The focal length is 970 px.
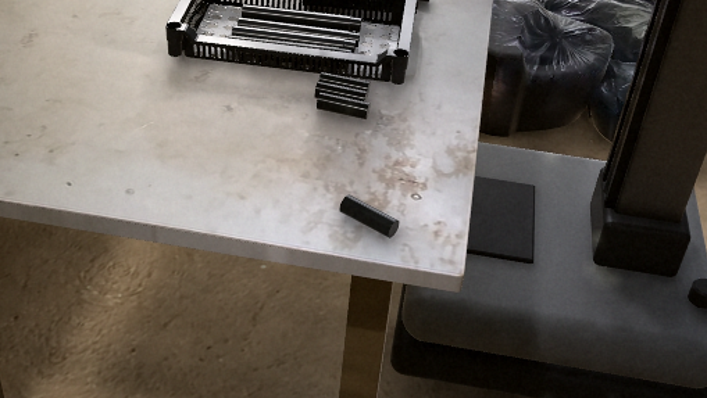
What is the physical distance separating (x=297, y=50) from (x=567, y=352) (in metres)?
0.664

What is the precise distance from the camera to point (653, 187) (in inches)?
56.88

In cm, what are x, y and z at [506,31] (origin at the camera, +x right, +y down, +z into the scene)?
(32.4, -35.6, 206.8)

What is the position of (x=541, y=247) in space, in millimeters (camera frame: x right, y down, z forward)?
(295, 77, 1539)

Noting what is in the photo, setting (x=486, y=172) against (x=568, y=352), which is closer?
(x=568, y=352)

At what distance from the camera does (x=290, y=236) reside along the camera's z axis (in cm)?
83.4

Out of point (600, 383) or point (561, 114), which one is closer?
point (600, 383)

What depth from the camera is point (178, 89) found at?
1.001 metres

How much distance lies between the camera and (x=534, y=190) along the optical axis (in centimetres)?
164.4

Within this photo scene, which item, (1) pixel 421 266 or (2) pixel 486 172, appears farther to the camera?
(2) pixel 486 172

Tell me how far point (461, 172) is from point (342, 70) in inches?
8.21

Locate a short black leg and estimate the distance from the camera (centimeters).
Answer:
[357, 111], 97.3 centimeters

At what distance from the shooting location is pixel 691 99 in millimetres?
1347

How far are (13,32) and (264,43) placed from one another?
0.940ft

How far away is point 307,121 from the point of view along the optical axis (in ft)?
3.194

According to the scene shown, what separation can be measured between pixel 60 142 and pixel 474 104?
0.421m

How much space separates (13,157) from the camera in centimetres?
89.0

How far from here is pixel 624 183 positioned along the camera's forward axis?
4.762 ft
